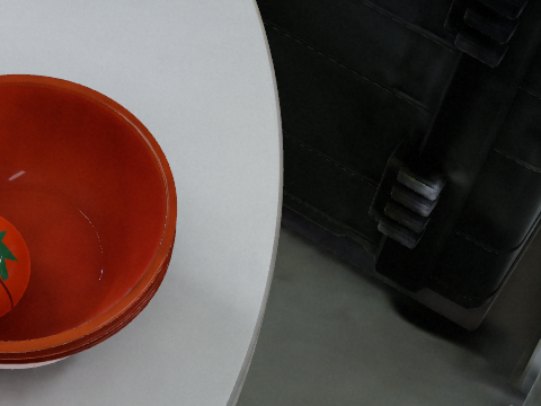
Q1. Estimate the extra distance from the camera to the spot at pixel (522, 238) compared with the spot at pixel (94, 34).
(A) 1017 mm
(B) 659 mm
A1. B

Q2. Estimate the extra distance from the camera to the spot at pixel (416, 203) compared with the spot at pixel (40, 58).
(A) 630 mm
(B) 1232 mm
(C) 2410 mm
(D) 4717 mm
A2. A

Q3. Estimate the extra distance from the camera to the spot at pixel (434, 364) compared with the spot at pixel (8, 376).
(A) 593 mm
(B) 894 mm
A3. B

